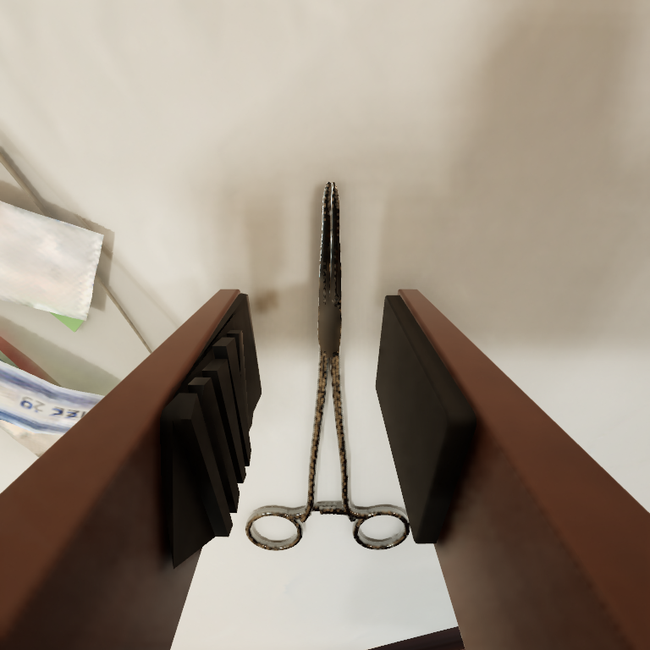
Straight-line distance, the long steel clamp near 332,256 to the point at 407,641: 182.9 cm.
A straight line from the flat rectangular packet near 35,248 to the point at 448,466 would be 10.1 cm long.
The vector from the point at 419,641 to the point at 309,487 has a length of 172.1 cm.
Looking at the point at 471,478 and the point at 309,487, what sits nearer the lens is the point at 471,478.
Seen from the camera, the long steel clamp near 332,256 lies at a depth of 7.6 cm.
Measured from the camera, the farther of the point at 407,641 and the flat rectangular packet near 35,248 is the point at 407,641.
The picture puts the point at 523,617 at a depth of 2.4 cm.
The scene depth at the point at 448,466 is 3.4 cm.
